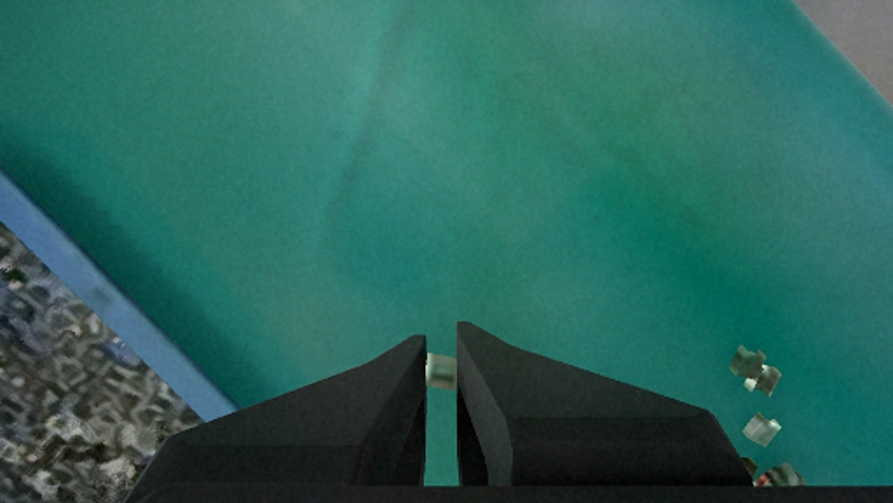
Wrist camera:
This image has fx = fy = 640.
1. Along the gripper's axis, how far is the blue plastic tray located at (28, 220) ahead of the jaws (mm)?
13 millimeters
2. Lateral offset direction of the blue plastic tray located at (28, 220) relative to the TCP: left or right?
Left
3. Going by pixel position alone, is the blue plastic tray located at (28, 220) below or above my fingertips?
Above
